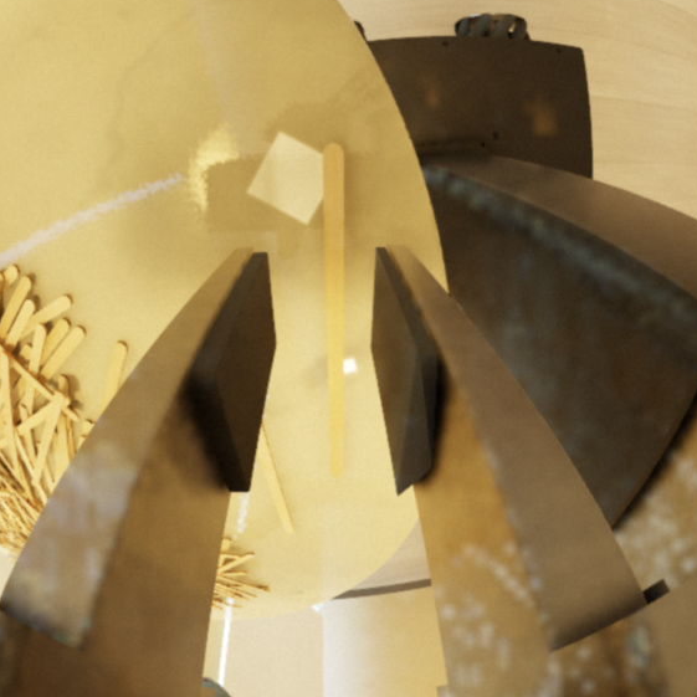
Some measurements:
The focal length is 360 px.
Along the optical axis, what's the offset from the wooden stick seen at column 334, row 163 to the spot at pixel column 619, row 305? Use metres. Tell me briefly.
0.021 m behind.
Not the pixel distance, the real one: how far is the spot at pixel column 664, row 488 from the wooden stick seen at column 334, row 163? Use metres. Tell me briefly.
0.163 m or so.
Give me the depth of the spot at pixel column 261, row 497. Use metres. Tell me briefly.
Maybe 0.171 m.
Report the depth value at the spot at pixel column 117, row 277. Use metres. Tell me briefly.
Approximately 0.101 m.
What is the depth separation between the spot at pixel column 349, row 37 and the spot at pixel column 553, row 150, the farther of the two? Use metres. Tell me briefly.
Around 0.428 m deeper.
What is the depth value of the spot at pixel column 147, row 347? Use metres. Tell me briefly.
Roughly 0.116 m from the viewpoint.
